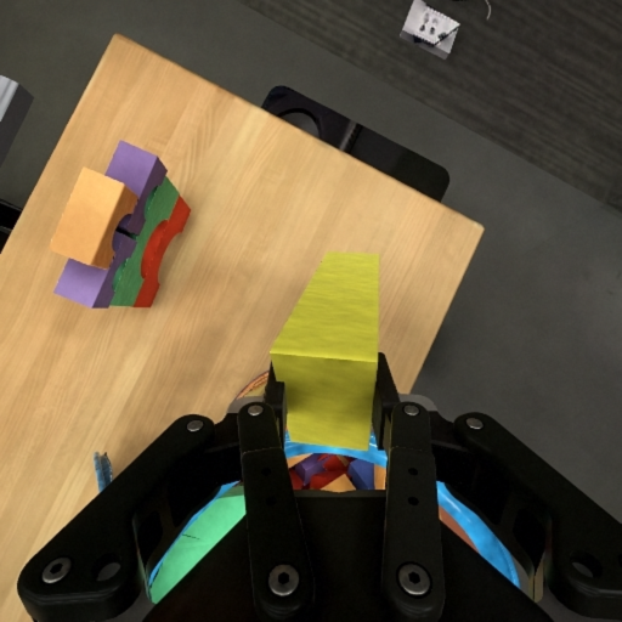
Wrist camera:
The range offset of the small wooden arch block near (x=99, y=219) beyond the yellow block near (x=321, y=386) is 18.1cm.
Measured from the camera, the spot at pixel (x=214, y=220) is 55.6cm away.
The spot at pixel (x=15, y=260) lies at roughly 52.9cm from the camera.
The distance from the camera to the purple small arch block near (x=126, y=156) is 36.6cm.
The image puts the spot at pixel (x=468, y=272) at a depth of 164.1cm.
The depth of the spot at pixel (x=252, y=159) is 56.2cm.
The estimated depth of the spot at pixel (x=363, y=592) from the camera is 8.0cm.
